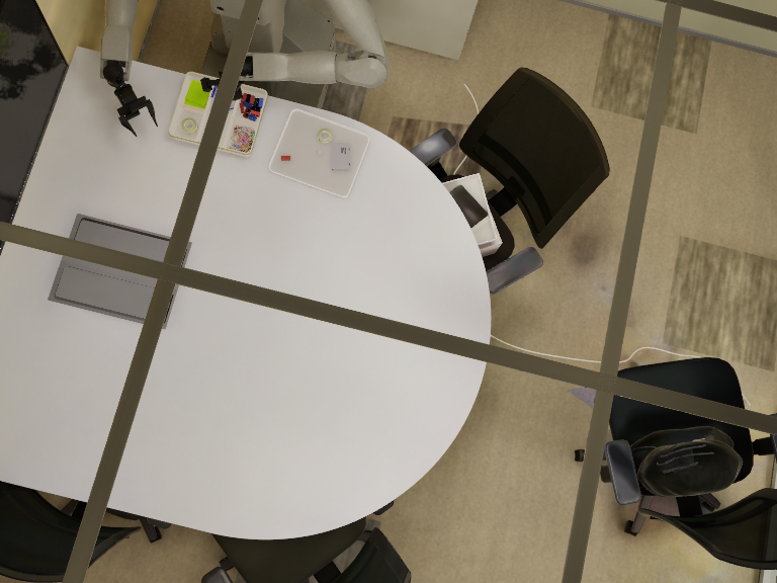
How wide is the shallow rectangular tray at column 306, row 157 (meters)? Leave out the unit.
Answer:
0.30
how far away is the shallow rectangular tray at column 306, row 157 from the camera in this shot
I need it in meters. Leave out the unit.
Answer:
3.24
